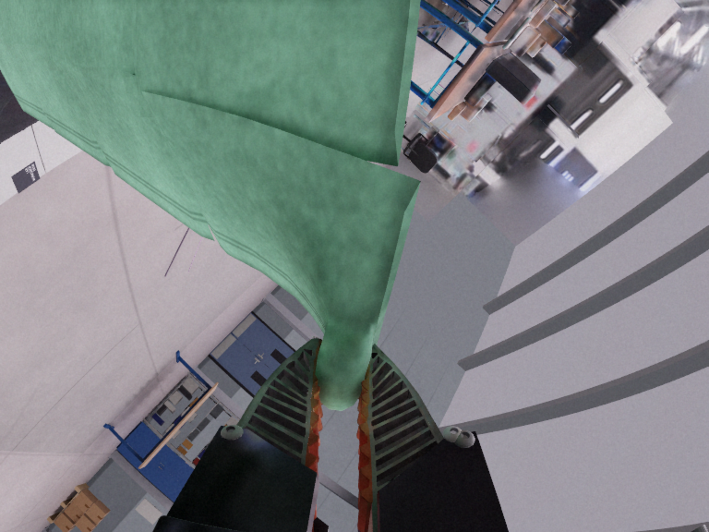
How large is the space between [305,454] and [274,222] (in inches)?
2.16

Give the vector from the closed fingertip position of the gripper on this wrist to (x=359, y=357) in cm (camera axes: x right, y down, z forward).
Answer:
(0.4, -0.7, -2.4)

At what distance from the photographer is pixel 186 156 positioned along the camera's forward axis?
0.09 meters

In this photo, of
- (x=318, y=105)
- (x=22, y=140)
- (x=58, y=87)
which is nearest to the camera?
(x=318, y=105)

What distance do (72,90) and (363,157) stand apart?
135 mm

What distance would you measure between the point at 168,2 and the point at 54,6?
7.3 cm

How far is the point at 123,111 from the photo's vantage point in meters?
0.10

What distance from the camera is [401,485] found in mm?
57

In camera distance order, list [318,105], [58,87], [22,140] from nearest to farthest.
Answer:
[318,105] → [58,87] → [22,140]

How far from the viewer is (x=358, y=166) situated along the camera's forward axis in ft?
0.21

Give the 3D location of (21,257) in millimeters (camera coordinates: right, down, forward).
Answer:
(-1608, -42, 1250)

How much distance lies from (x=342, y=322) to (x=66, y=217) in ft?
6.45

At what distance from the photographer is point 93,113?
0.365ft

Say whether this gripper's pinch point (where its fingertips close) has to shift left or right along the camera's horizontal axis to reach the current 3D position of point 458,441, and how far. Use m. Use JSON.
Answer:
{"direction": "right", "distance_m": 0.023}

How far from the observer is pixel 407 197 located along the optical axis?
64mm

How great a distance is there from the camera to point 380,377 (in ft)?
0.30

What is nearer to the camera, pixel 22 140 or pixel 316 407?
pixel 316 407

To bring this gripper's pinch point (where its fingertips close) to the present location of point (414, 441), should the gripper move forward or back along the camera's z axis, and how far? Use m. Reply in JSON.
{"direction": "back", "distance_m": 0.035}

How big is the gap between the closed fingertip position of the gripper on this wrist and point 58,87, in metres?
0.17

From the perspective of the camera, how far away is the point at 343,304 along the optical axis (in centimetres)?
8.2

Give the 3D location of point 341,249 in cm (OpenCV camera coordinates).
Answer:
(-0.3, -0.3, 7.7)

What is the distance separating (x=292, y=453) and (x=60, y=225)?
1993mm

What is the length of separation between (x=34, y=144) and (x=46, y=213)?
1.29m

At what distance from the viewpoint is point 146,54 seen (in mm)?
70

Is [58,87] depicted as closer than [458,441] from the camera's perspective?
No

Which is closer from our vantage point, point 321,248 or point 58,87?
point 321,248

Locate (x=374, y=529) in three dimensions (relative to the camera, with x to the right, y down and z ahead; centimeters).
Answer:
(0.3, 4.4, 5.0)
